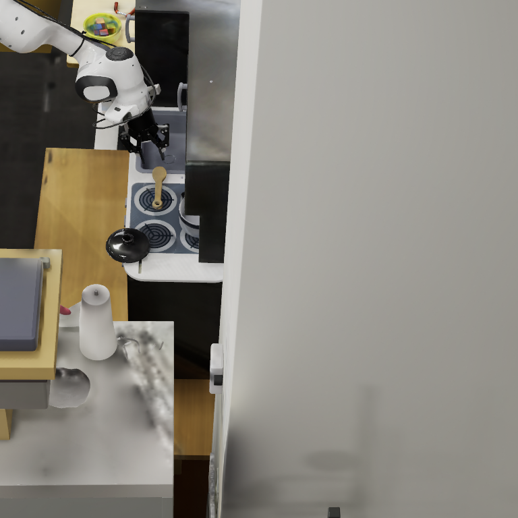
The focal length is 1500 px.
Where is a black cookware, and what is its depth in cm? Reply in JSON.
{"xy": [123, 249], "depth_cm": 397.6}
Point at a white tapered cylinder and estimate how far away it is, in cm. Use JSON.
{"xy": [97, 343], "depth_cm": 345.8}
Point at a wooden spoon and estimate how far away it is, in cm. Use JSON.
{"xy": [158, 179], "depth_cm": 416.7}
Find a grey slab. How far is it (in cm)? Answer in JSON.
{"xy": [19, 391], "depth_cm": 320.2}
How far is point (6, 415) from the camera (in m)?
3.273
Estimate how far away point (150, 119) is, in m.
3.994
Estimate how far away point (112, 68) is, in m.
3.870
